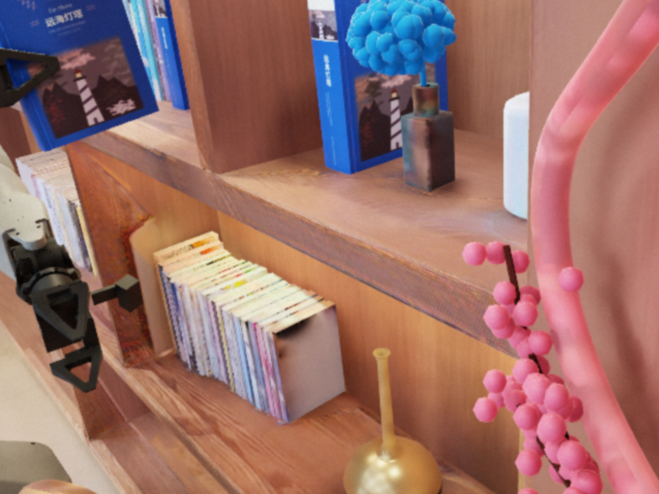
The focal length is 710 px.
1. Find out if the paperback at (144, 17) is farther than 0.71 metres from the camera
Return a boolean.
true
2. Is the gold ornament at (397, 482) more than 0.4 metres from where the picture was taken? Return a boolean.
true
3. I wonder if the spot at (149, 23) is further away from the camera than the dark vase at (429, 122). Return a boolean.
true
